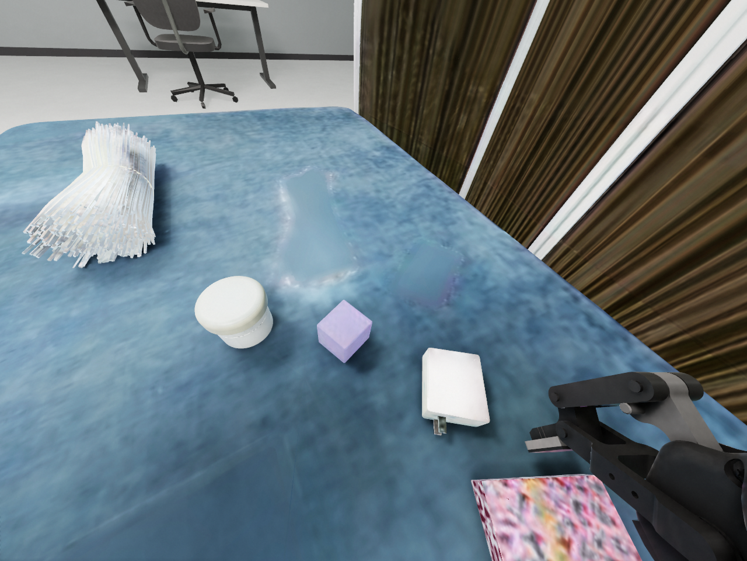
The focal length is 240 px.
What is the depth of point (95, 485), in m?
0.160
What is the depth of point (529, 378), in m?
0.234
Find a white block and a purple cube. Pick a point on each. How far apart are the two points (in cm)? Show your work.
White block: pixel (459, 388), depth: about 19.6 cm
Purple cube: pixel (344, 339), depth: about 20.5 cm
Gap in the image plane: about 10.4 cm
Depth gap = 20.5 - 19.6 = 0.9 cm
Distance = sqrt(gap in the image plane^2 + depth gap^2) = sqrt(10.4^2 + 0.9^2) = 10.4 cm
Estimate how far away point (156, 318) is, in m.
0.238
